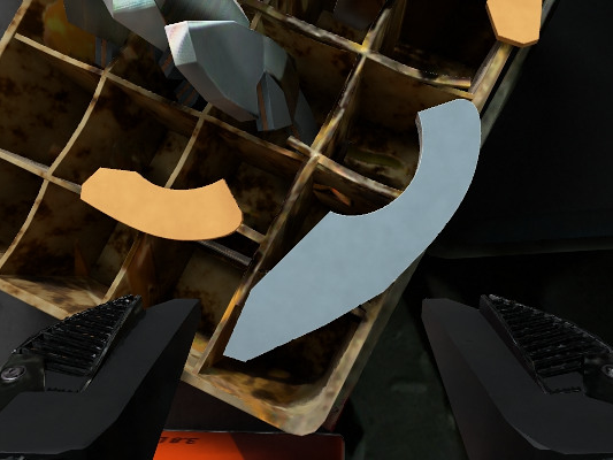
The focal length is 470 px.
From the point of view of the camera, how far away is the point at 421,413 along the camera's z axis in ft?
2.321

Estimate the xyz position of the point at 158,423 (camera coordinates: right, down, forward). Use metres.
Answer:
(-0.040, 0.052, 0.128)

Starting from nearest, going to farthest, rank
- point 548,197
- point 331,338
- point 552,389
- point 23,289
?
point 552,389 < point 23,289 < point 331,338 < point 548,197

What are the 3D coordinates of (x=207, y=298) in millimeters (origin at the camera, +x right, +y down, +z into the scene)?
(-80, 55, 386)

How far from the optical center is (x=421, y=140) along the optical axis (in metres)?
0.267

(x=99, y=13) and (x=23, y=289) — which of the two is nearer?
(x=99, y=13)

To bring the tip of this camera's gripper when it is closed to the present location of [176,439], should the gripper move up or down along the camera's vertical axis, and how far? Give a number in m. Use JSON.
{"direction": "down", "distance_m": 0.139}

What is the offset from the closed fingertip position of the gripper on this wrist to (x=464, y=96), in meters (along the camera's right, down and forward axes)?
(0.091, -0.101, 0.082)

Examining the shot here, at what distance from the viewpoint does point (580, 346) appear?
12.8 centimetres

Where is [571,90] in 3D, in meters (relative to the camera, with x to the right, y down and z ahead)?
(0.268, -0.141, 0.477)

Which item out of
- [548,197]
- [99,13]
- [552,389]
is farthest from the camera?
[548,197]

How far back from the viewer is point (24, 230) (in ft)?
0.974

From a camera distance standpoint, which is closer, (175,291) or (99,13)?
(99,13)

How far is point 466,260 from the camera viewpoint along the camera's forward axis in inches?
28.53

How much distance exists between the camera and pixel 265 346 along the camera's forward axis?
0.258 meters

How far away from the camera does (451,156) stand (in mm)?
258

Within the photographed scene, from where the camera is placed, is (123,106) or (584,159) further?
(584,159)

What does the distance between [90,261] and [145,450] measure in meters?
0.302

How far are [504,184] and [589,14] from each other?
19.8cm

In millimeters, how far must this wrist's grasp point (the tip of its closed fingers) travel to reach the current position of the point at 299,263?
65

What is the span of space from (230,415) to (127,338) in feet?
0.900

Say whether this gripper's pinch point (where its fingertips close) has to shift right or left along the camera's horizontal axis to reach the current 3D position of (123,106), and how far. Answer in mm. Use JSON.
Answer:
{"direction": "left", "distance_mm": 128}

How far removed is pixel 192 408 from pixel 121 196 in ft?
0.651

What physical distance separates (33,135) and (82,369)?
0.991 feet

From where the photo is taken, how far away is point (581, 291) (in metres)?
0.706

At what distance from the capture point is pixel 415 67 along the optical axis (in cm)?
39.1

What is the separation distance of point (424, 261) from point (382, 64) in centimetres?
49.1
